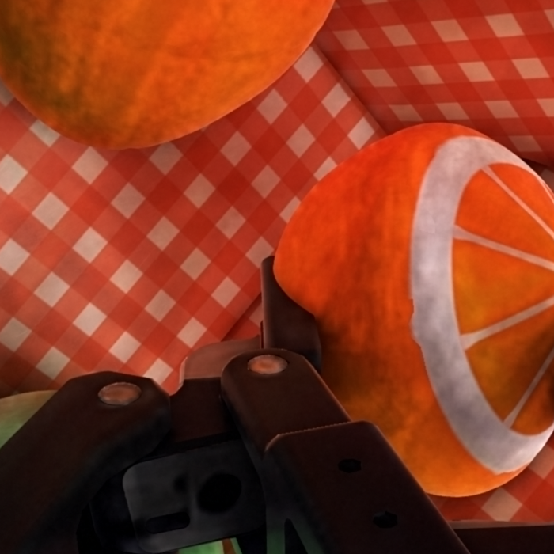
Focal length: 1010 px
The surface at <540, 20> or the plush orange located at <470, 371>: which one is farther away from the camera? Answer in JSON.
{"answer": "surface at <540, 20>"}

Find the distance between the surface at <179, 316> and the camera. Report lengths in centimeters. Answer in JSON.
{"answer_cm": 20.2}

Please report the distance between the lens and the surface at <201, 259>. Report lengths in centimeters. Answer in JSON.
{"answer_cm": 20.0}

Tell me the distance from the camera to the surface at <367, 498>. Report lengths in centimeters. Answer in JSON.
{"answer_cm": 9.3}

In this photo, does the surface at <392, 539> lie less than 4 centimeters from the point the shot was taken from? Answer in JSON.
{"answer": false}

please estimate depth for the surface at <21, 491>
Report lengths in centimeters. Answer in JSON.
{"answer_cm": 10.2}

